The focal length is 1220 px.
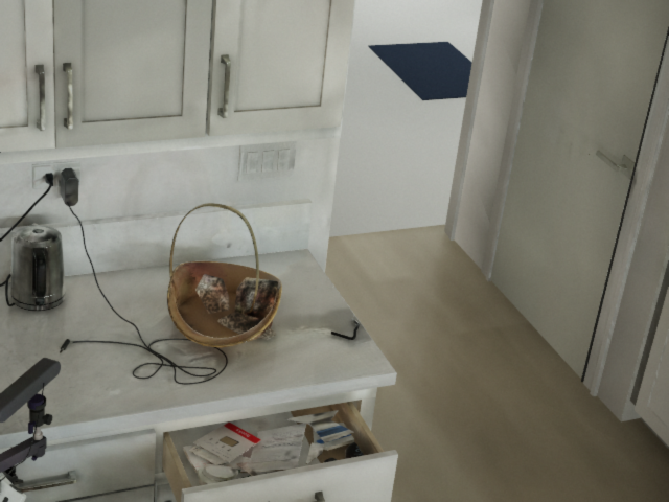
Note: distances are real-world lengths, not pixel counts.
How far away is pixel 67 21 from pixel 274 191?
967 mm

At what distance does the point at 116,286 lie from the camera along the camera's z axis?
129.18 inches

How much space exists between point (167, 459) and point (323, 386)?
1.356ft

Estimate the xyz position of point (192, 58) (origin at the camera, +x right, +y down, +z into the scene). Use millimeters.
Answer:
(-323, -439, 2787)

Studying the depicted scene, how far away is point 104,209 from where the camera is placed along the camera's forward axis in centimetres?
327.2

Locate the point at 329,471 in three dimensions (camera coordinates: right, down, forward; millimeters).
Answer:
(-11, 512, 2850)

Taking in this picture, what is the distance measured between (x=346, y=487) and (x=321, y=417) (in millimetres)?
247

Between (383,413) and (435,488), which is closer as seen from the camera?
(435,488)

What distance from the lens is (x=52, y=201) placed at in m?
3.202

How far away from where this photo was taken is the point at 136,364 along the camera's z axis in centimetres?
298.5

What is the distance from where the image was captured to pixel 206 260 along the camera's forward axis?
344.0 cm

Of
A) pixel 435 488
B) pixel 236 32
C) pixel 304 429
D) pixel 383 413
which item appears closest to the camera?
pixel 236 32

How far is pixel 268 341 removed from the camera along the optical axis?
3.127 m

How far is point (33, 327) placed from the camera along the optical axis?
10.089ft

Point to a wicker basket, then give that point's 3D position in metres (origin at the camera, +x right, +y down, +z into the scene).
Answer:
(202, 326), at (-0.340, 0.195, 3.144)

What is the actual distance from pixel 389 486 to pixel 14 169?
1.236 metres

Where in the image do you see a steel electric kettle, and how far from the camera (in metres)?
(44, 254), 3.041 metres

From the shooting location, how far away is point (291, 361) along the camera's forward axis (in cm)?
306.1

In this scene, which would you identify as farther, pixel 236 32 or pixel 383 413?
pixel 383 413
